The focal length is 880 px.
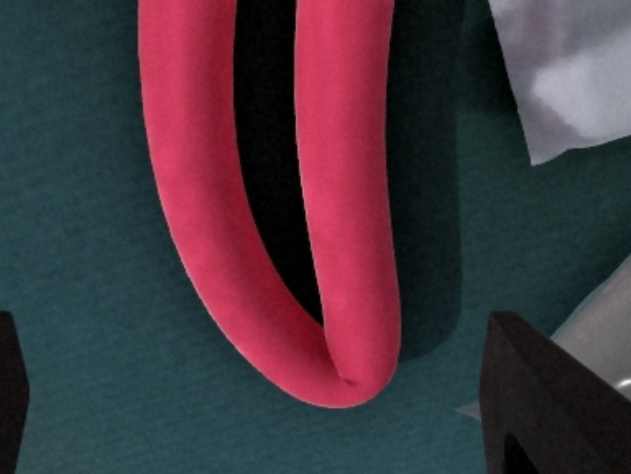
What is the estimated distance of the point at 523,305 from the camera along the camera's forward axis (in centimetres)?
17.8

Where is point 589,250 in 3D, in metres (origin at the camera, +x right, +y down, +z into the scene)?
(0.053, 0.003, 0.170)

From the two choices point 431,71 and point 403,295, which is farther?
point 403,295

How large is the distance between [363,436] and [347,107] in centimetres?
9.1

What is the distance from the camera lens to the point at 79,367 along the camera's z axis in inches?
7.37

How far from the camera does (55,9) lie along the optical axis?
0.14m

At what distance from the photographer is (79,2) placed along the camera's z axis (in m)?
0.14

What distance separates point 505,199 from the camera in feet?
0.54

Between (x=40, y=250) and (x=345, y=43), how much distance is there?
77 millimetres

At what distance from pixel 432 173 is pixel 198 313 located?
5.6cm

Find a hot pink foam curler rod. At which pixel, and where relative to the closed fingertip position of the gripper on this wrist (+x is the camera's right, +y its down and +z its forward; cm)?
(329, 178), offset (1.0, -2.4, 3.4)

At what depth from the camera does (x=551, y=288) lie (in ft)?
0.58

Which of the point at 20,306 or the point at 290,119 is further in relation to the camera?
the point at 20,306

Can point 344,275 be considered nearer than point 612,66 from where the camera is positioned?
No

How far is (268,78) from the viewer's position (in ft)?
0.49

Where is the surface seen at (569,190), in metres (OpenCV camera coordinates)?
(0.047, -0.009, 0.163)

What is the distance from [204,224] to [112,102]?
0.089 feet

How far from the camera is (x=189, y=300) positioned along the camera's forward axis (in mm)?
177
